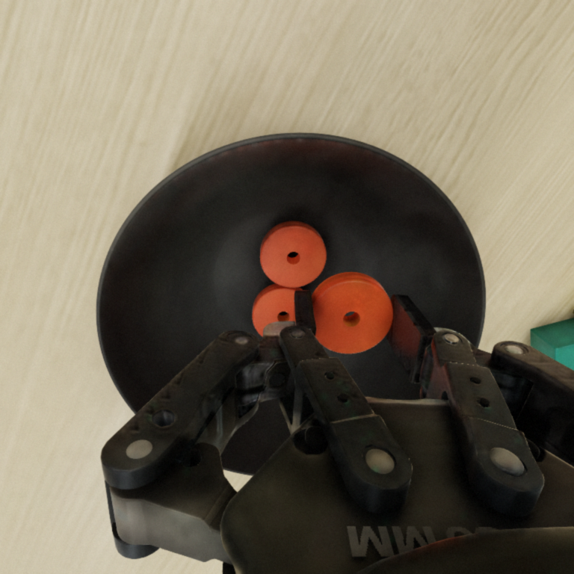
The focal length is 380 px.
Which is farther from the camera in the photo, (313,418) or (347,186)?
(347,186)

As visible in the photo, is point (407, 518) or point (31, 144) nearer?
point (407, 518)

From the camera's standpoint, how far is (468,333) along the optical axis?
0.18 meters

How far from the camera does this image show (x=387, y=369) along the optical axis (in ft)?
0.74

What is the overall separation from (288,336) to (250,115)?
0.413 feet

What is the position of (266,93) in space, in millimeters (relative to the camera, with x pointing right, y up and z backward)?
(-10, 96, -188)

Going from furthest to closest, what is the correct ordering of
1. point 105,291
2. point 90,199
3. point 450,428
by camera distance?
point 90,199 > point 105,291 > point 450,428

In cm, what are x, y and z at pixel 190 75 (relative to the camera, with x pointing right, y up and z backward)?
(-4.7, 10.3, -18.3)

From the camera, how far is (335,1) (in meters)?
0.17

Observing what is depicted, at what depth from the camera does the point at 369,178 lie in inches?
7.06

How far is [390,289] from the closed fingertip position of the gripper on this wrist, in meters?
0.06

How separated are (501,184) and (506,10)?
83 millimetres

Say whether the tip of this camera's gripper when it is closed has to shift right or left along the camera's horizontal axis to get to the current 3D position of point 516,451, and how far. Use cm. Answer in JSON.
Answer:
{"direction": "right", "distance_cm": 1.8}

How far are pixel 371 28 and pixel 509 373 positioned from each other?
6.49 inches

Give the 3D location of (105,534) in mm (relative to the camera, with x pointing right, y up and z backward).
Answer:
(-149, -203, -309)

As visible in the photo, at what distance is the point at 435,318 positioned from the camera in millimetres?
202

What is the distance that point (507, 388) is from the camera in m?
0.12

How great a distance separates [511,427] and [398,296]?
0.274 feet

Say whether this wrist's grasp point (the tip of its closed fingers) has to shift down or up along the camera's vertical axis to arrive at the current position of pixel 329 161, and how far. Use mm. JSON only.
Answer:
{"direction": "up", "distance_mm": 70}

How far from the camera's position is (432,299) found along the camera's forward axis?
0.20m

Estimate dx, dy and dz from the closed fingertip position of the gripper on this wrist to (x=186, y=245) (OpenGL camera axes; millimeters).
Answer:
(-83, 34, -32)

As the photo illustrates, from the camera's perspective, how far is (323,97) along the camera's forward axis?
190 mm

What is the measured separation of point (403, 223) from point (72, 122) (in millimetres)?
175

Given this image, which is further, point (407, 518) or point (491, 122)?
point (491, 122)

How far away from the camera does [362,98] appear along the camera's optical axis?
0.628 feet

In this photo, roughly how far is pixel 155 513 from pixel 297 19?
20.1cm

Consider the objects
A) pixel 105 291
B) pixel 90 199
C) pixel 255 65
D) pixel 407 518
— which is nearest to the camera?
pixel 407 518
